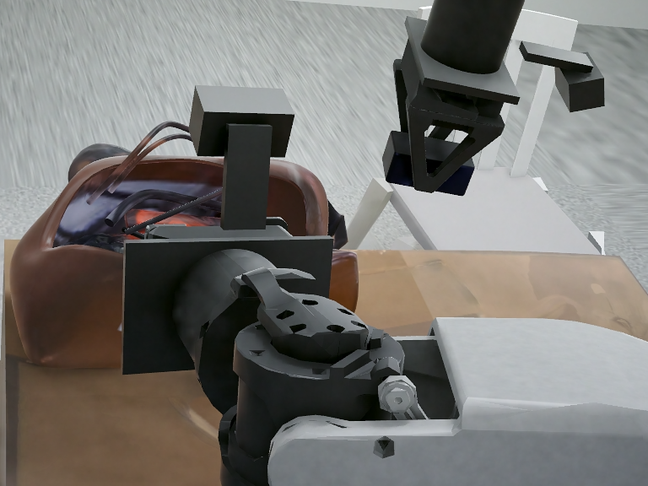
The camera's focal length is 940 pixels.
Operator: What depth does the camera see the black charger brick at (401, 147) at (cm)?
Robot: 67.4
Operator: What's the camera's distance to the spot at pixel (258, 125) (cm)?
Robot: 42.0
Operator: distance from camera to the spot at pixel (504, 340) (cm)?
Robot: 35.3
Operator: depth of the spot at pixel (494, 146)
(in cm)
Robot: 236.8
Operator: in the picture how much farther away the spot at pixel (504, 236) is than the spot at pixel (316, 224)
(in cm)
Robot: 147.1
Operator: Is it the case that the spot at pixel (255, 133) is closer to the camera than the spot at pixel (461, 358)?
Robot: Nope
